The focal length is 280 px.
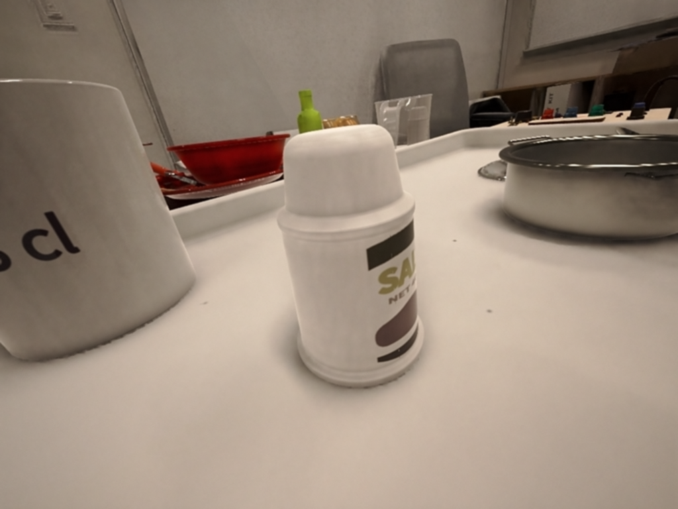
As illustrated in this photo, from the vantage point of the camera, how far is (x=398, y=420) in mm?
74

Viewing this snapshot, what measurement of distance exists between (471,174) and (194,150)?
31.3 centimetres

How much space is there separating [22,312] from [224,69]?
1.25 meters

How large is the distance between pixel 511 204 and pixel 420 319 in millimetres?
114

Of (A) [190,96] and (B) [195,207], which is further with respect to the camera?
(A) [190,96]

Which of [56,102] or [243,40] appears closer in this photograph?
[56,102]

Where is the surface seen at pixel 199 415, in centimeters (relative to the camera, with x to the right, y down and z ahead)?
(-4.1, 4.7, 8.2)

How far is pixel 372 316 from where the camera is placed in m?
0.07

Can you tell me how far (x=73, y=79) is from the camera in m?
0.84

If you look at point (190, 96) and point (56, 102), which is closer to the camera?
point (56, 102)

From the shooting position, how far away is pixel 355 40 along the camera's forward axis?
4.495 feet

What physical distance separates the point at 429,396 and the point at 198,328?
95 millimetres

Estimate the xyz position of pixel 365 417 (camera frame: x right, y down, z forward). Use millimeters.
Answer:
(7, 44, 75)

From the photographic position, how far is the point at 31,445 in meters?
0.08

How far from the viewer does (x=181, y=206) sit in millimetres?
348

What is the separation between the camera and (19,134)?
0.09m

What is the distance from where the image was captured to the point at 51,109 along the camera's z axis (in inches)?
3.67
